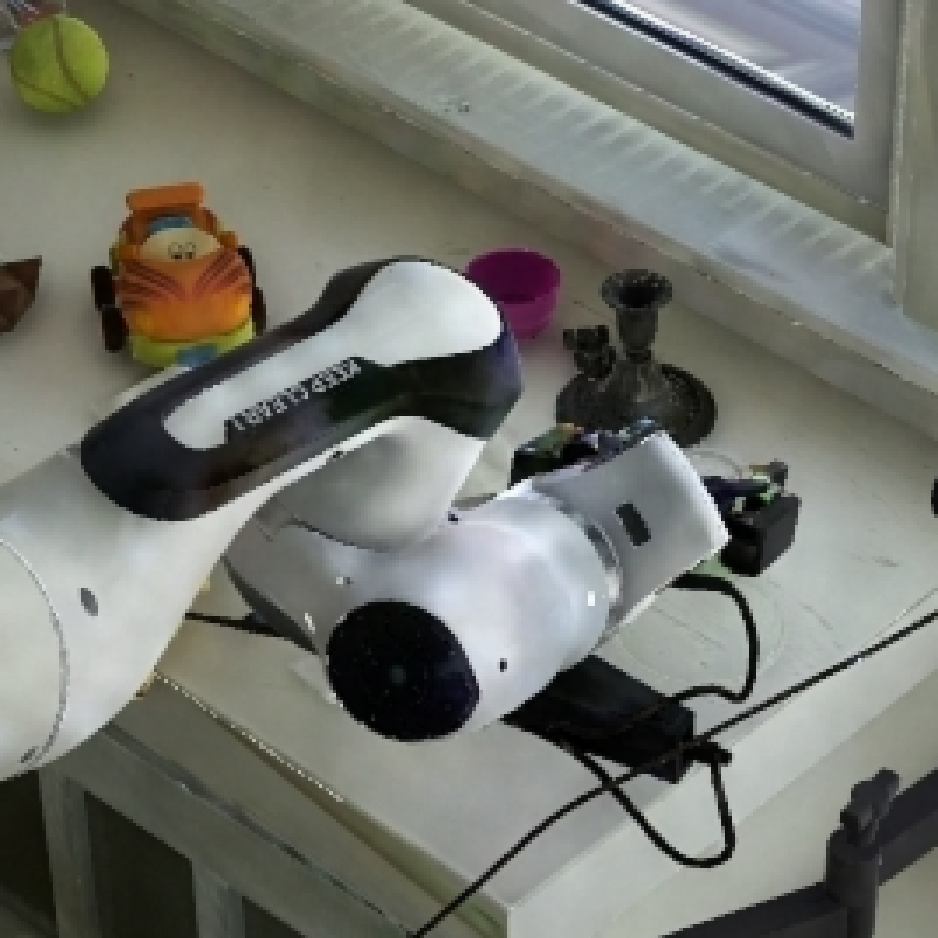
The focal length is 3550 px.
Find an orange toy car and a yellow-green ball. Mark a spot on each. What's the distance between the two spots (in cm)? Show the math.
Orange toy car: pixel (183, 271), depth ≈ 209.0 cm
Yellow-green ball: pixel (54, 68), depth ≈ 228.9 cm
Offset across the image ≈ 17.7 cm
Depth offset = 228.9 - 209.0 = 19.9 cm
Distance = √(offset across the image² + depth offset²) = √(17.7² + 19.9²) = 26.6 cm
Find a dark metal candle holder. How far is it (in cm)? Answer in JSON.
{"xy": [621, 386], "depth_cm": 205.5}
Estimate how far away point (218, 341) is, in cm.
209.3
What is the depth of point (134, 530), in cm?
143.8
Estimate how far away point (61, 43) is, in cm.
229.2
